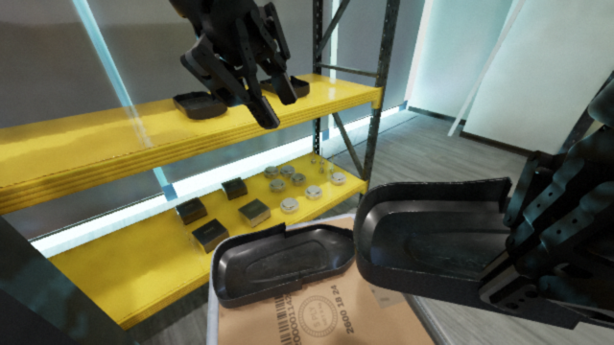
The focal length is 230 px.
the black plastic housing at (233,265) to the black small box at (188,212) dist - 71.9 centimeters
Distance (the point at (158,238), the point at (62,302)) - 57.1 centimeters
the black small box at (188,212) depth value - 107.2 centimeters
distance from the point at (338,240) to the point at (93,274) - 99.1 centimeters
